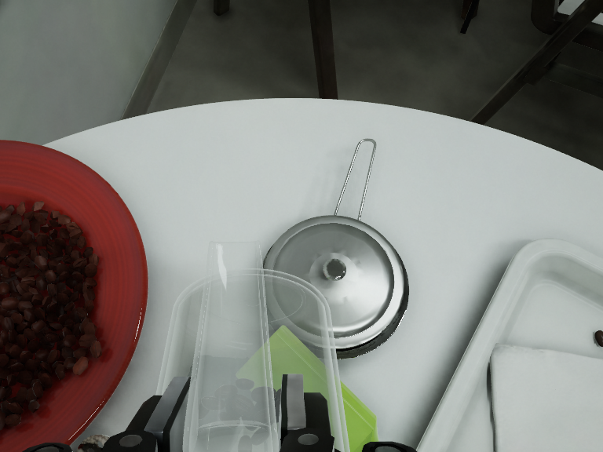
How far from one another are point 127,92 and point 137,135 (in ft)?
2.793

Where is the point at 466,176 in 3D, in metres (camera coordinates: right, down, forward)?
(0.131, -0.039, 0.453)

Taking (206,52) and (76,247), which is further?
(206,52)

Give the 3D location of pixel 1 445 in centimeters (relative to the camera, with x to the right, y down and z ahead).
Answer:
(-18.1, 13.3, 34.4)

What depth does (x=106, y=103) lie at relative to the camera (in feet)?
3.831

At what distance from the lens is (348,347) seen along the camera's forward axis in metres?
0.363

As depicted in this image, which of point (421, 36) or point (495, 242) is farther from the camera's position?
point (421, 36)

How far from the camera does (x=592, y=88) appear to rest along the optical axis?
3.346 feet

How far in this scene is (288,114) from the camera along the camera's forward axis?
47.9 cm

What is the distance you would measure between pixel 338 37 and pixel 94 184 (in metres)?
1.194

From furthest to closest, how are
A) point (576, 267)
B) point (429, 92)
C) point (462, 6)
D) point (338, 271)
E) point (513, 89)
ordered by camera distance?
point (462, 6) → point (429, 92) → point (513, 89) → point (576, 267) → point (338, 271)

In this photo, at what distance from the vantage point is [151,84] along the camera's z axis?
136.2cm

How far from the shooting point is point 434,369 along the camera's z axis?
38.5cm

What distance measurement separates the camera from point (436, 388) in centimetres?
37.9

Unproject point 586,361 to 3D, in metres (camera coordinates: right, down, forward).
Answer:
(0.185, 0.088, 0.373)

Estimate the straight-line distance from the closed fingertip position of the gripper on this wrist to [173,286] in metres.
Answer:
0.241

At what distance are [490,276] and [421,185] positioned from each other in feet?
0.287

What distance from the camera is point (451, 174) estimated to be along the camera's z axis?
1.489 feet

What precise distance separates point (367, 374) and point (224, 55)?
1.229 meters

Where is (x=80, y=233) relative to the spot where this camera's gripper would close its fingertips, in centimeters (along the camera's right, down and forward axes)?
(-13.8, -4.9, 22.6)

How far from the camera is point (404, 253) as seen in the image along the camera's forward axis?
0.423 metres

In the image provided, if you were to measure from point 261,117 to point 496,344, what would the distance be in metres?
0.255

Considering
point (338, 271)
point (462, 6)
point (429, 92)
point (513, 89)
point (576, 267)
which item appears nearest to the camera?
point (338, 271)

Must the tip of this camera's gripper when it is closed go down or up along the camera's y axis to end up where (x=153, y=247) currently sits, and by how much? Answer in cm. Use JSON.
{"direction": "up", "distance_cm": 3.9}

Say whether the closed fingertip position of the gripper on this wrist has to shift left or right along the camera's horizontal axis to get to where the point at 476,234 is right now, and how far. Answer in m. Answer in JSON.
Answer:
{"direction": "right", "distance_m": 0.151}

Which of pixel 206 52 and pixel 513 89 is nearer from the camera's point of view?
pixel 513 89

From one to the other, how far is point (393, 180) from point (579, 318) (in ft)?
0.541
